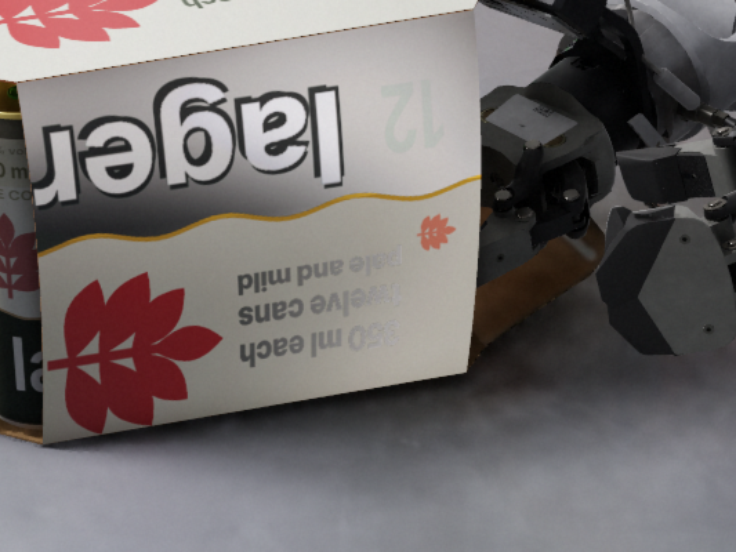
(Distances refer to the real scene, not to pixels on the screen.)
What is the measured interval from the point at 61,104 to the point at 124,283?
0.09 metres

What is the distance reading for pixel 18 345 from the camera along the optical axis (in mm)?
1099

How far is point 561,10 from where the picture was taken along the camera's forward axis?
1125 millimetres

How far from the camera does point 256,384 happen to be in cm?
114.1

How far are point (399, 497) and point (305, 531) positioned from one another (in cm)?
4.8

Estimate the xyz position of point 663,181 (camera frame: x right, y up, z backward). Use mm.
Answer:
(125, 40, -1083)

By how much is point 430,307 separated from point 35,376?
7.11 inches

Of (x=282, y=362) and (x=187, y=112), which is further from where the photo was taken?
(x=282, y=362)

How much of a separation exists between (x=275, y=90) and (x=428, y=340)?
15.3 centimetres

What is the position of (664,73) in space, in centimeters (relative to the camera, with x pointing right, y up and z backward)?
(14.0, 9.5, -121.0)

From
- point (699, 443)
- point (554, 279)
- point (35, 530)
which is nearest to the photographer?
point (35, 530)

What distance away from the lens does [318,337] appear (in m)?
1.14

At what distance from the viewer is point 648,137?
48.14 inches

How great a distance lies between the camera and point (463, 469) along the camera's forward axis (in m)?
1.11

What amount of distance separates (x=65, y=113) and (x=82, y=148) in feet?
0.06

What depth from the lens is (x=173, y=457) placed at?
43.87 inches

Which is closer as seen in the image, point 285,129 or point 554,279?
point 285,129

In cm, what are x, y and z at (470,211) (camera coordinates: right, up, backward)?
(4.5, 2.8, -113.7)

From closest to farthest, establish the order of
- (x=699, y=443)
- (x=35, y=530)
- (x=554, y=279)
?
(x=35, y=530), (x=699, y=443), (x=554, y=279)

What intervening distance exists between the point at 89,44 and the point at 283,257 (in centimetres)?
12.9

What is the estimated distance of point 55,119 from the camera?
1047mm

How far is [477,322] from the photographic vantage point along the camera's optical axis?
3.985ft

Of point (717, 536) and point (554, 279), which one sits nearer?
point (717, 536)
